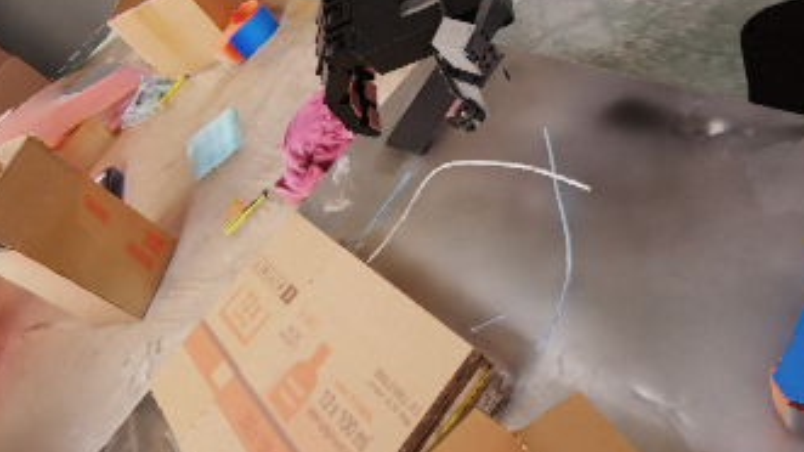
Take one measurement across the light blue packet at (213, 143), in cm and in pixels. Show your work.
True size ~ 12.0 cm
Edge pixels: (190, 162), (237, 124)
Size in the image = sqrt((237 - 190)**2 + (162 - 124)**2) = 60 px
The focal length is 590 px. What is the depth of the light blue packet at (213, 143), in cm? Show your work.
Depth = focal length * true size / size in the image = 590 * 12.0 / 60 = 118.0 cm
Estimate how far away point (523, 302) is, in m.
0.590
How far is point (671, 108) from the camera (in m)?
0.627
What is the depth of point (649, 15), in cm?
178.3
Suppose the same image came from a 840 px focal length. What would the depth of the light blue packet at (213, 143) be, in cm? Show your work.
Depth = focal length * true size / size in the image = 840 * 12.0 / 60 = 168.0 cm
